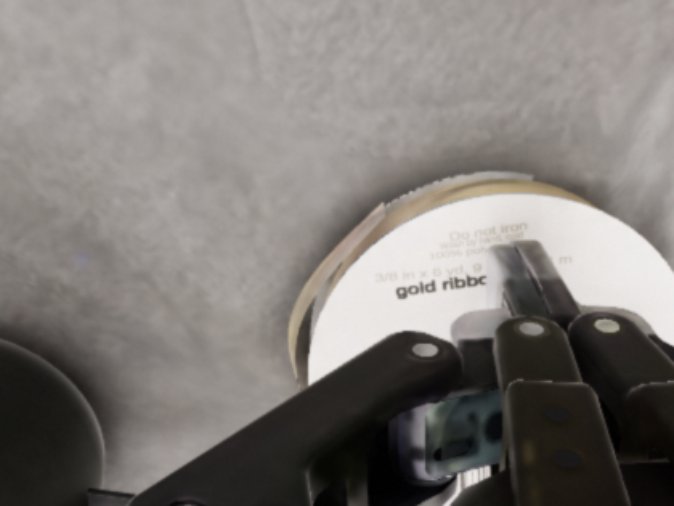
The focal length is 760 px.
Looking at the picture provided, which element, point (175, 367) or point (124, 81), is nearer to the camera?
point (124, 81)

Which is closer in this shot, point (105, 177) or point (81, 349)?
point (105, 177)

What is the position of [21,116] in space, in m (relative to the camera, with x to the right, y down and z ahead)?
(-0.079, -0.034, 0.193)

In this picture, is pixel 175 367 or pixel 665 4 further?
pixel 175 367

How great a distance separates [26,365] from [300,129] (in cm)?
9.6

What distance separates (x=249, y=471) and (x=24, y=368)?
0.431 feet

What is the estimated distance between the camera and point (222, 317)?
0.702ft

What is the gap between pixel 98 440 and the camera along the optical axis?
21.6 centimetres

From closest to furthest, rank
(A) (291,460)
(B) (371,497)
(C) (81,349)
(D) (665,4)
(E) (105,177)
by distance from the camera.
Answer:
(A) (291,460)
(B) (371,497)
(D) (665,4)
(E) (105,177)
(C) (81,349)

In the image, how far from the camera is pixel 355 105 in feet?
0.621

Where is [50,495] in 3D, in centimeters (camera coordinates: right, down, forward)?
(-6.9, 5.8, 18.5)

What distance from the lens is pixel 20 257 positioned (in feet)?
0.671

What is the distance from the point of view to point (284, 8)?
0.181 metres

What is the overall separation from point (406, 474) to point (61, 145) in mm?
126

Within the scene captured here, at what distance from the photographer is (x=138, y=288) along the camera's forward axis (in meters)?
0.213

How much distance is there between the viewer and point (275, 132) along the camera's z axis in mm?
193

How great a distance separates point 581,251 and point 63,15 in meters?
0.137

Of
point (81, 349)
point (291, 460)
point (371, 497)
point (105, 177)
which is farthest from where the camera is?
point (81, 349)

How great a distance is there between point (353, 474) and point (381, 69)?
11.1cm

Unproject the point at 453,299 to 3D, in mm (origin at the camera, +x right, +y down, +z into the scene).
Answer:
(29, 11, 187)

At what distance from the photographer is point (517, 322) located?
0.411ft

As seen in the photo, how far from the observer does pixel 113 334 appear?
218mm

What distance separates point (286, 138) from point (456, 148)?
0.143 feet
